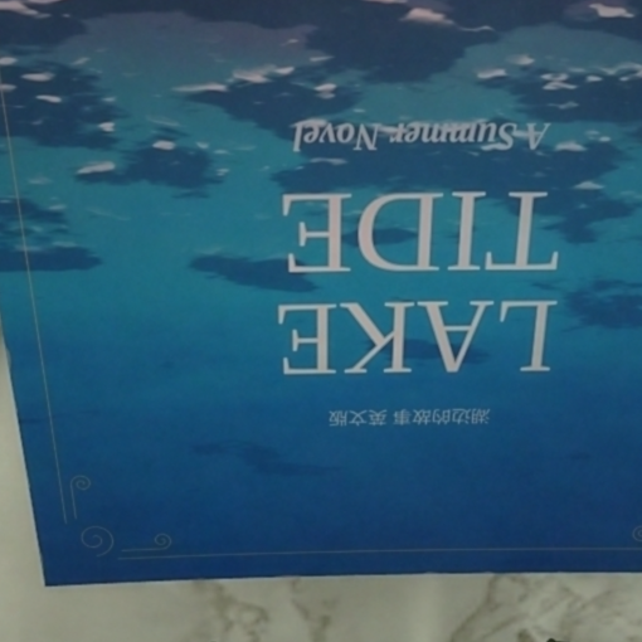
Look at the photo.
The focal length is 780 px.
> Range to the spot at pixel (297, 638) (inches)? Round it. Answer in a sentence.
The spot at pixel (297, 638) lies at roughly 8 inches from the camera.
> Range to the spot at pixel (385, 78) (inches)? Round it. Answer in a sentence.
The spot at pixel (385, 78) lies at roughly 5 inches from the camera.
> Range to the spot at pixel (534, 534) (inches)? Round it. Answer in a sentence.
The spot at pixel (534, 534) lies at roughly 6 inches from the camera.
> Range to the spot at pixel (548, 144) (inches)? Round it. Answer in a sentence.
The spot at pixel (548, 144) lies at roughly 5 inches from the camera.
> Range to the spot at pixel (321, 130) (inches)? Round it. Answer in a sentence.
The spot at pixel (321, 130) lies at roughly 5 inches from the camera.
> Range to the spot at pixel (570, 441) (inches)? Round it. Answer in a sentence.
The spot at pixel (570, 441) lies at roughly 6 inches from the camera.
